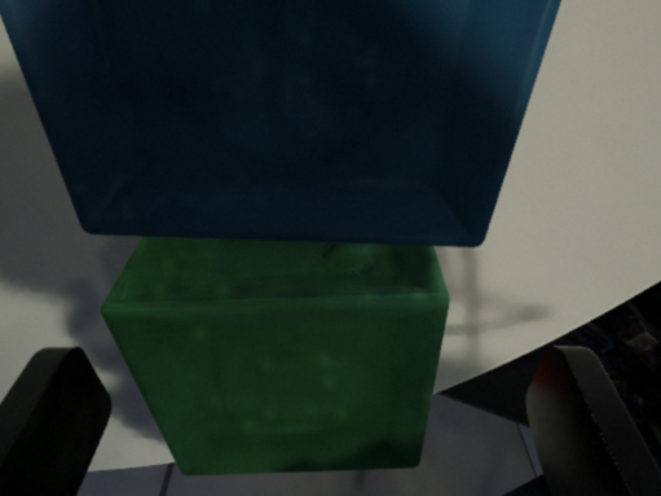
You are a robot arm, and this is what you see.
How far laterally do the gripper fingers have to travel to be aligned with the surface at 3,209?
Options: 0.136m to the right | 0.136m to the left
0.136m to the left

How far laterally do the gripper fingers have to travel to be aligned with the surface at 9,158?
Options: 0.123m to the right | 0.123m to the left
0.123m to the left

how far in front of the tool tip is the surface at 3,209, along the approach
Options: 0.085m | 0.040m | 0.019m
0.085m

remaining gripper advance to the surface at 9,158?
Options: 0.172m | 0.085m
0.085m

